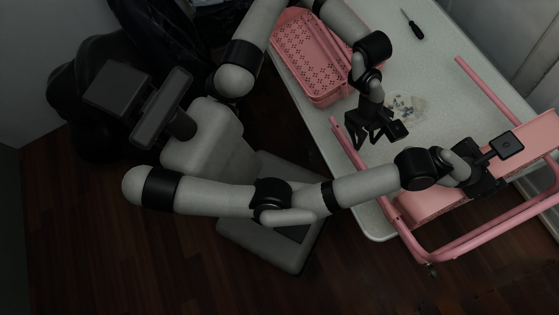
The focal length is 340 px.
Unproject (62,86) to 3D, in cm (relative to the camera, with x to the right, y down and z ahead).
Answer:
(-107.2, -34.9, 168.5)

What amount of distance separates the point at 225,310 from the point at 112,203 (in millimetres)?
967

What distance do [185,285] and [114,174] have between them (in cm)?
86.2

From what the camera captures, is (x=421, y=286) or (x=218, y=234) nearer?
(x=421, y=286)

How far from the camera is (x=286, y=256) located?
60.49 inches

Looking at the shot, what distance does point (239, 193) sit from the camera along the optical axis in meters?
0.678

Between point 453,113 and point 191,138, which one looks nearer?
point 191,138

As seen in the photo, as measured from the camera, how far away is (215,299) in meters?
1.740

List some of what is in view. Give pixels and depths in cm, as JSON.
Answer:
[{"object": "pink tray", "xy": [316, 57], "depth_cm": 122.4}, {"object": "pink rod", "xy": [348, 143], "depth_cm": 92.3}]

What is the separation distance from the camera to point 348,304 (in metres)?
1.585

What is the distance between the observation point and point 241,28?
2.494 ft

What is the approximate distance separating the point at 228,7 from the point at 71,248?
166.7 cm

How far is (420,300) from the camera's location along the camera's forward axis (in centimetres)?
152.0

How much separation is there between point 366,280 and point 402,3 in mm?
1196

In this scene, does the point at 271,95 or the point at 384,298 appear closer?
the point at 384,298

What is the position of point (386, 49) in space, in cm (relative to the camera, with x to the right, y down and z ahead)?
(21.3, -21.5, 68.1)

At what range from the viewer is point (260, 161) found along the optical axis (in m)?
1.127

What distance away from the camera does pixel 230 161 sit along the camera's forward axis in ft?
3.103
